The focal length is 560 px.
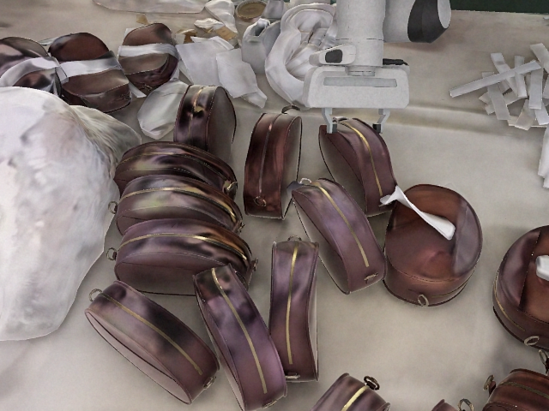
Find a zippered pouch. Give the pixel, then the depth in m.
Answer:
(232, 316), 0.807 m

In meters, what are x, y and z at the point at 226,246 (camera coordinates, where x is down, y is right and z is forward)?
(0.067, -0.080, 0.925)

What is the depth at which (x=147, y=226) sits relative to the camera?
930 mm

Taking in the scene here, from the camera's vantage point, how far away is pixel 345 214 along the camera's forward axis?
2.993ft

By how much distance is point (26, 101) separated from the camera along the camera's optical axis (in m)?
1.001

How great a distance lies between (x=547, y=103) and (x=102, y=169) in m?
0.981

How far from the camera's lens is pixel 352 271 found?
0.899 metres

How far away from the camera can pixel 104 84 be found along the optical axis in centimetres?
125.6

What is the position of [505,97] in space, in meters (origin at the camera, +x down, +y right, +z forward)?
(-0.250, 0.533, 1.296)

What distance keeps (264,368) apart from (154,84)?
0.832 m

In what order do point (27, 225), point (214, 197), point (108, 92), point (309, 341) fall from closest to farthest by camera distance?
point (309, 341) → point (27, 225) → point (214, 197) → point (108, 92)

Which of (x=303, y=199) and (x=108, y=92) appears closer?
(x=303, y=199)

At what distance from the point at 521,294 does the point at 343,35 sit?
0.529 metres

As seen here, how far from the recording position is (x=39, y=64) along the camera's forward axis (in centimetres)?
121.1

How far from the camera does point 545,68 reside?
1.325 metres

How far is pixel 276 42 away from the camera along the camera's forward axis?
1.411 meters

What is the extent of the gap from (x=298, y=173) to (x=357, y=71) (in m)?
0.268

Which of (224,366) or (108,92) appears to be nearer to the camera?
(224,366)
